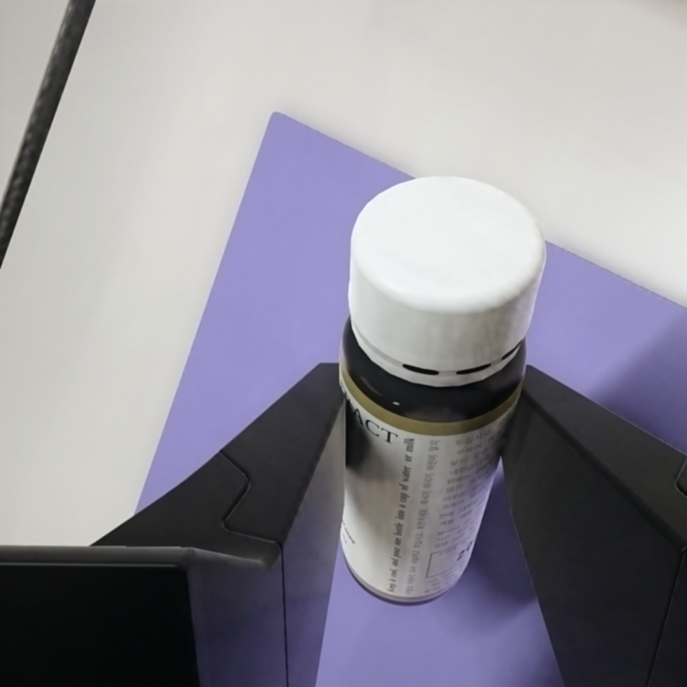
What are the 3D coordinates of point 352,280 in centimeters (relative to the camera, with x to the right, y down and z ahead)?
(0.1, -0.7, 8.2)

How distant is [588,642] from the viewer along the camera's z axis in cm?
7.9

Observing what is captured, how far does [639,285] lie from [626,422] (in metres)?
0.059

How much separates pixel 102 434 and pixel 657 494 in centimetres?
23.1

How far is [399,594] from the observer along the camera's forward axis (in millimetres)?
126

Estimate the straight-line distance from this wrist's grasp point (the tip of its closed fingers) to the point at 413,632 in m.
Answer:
0.083

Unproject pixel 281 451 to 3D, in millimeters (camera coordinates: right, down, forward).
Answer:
(-6, 11, 77)

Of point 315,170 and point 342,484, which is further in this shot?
point 315,170

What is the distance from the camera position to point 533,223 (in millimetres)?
81

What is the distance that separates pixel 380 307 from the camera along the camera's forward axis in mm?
78

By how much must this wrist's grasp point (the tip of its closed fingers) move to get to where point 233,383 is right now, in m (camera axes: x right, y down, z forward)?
(-0.042, 0.004, 0.103)

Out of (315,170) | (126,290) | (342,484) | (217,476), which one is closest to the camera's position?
(217,476)

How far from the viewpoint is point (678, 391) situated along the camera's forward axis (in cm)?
13.2

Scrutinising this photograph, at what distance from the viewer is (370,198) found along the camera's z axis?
18.0cm

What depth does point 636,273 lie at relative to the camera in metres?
0.140

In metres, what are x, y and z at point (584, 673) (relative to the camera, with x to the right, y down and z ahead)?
(0.026, 0.036, 0.080)

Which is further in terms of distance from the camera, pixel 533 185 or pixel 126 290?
pixel 126 290

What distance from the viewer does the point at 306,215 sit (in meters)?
0.195

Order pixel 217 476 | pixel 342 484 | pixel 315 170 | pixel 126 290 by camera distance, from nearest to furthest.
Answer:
1. pixel 217 476
2. pixel 342 484
3. pixel 315 170
4. pixel 126 290

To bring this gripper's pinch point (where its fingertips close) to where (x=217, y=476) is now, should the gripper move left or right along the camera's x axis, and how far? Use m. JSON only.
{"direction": "left", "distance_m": 0.023}

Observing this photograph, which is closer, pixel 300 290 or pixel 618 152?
pixel 618 152

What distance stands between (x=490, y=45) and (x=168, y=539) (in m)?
0.137

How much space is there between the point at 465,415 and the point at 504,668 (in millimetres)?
93

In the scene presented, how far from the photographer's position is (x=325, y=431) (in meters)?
0.083

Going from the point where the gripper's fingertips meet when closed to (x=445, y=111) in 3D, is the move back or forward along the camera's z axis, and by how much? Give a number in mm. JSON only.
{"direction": "forward", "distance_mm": 57}

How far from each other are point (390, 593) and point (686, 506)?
0.230ft
